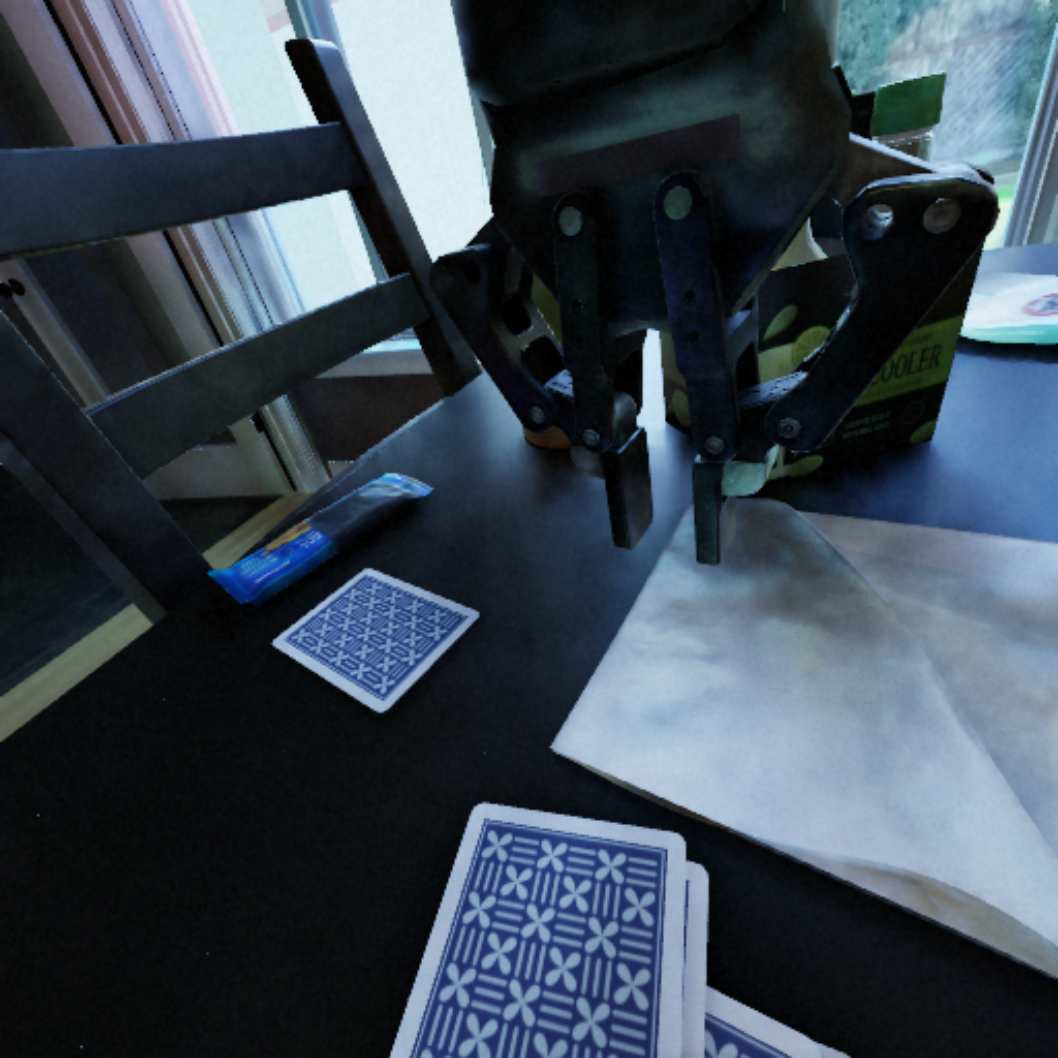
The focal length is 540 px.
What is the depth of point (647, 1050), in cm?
11.6
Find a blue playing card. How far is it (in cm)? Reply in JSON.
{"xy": [372, 618], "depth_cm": 26.9}
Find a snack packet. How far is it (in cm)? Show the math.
Location: (379, 496)
Opposite edges: (227, 592), (421, 483)
Apparent span = √((421 − 227)² + (592 − 483)²) = 223 px
Physical span ≈ 13.2 cm
Distance from the camera = focal length × physical span / apparent span = 540 × 13.2 / 223 = 32.0 cm
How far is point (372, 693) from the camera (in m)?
0.229
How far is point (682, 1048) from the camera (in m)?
0.116
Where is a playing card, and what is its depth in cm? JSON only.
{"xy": [697, 881], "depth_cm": 14.1}
